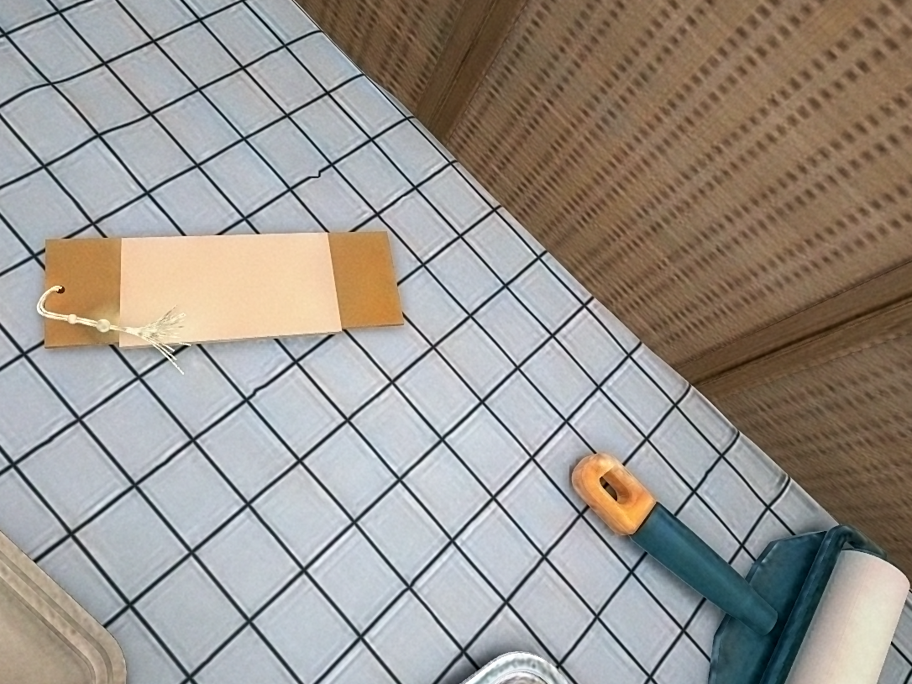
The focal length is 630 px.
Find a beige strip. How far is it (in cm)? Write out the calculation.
Location: (128, 279)
Opposite edges: (37, 308), (399, 299)
Apparent span = √((399 - 37)² + (308 - 299)²) = 362 px
Actual span ≈ 21.2 cm
Distance from the camera = focal length · actual span / apparent span = 630 · 21.2 / 362 = 36.9 cm
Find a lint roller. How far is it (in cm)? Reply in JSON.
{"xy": [807, 653], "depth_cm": 38.2}
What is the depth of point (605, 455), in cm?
39.6
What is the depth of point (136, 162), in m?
0.40
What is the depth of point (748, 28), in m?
0.54
